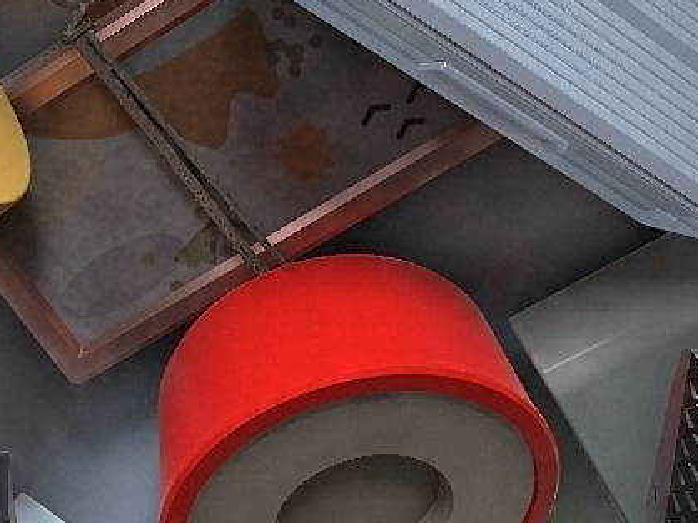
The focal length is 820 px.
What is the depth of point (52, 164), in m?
0.11
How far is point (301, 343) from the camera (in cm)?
9.7
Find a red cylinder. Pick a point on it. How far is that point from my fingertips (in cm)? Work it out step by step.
Where the fingertips would meet: pixel (330, 472), depth ≈ 10.3 cm
Red cylinder: pixel (393, 421), depth ≈ 9.7 cm
Forward = object depth - fingertip depth = 9.7 - 10.3 = -0.6 cm
Right of the fingertips ≈ 0.7 cm
Down from the fingertips ≈ -0.8 cm
Straight-line distance = √(forward² + right² + down²) = √((-0.6)² + 0.7² + (-0.8)²) = 1.2 cm
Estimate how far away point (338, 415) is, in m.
0.10
